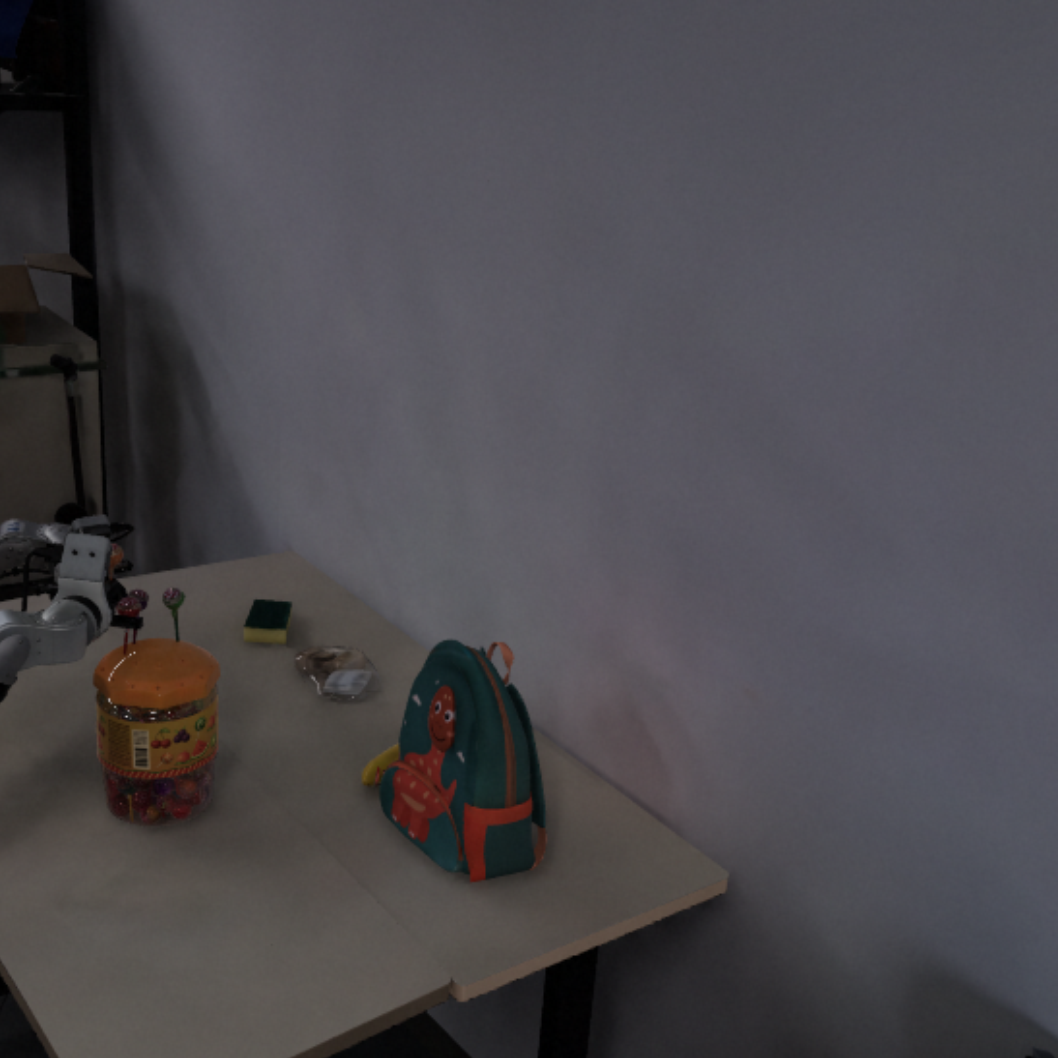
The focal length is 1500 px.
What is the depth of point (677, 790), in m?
2.043
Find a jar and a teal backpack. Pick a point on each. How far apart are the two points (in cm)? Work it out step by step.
Jar: pixel (173, 741), depth ~ 188.2 cm
Teal backpack: pixel (478, 770), depth ~ 182.4 cm
Offset in the image plane ~ 39.3 cm
Depth offset = 188.2 - 182.4 = 5.8 cm
Straight-line distance = sqrt(offset in the image plane**2 + depth offset**2) = sqrt(39.3**2 + 5.8**2) = 39.7 cm
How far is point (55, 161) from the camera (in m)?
3.312
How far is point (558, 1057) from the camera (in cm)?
196.6
